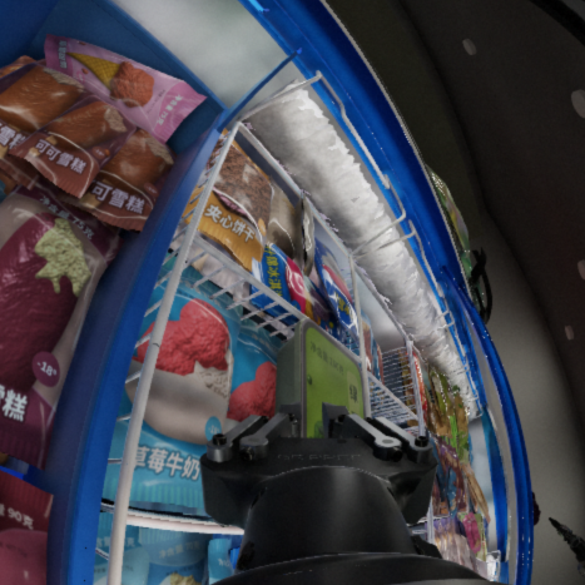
**Tell me the distance from the viewpoint to pixel (26, 132). Report lengths in centimetres.**
18.8

**distance pixel (167, 178) and the pink ice cream packet at pixel (159, 110)
Report lengths in centimetres.**
8.9

**If I drew a straight line from pixel (109, 84) to pixel (143, 522), how long would it be, in centimetres?**
39.4

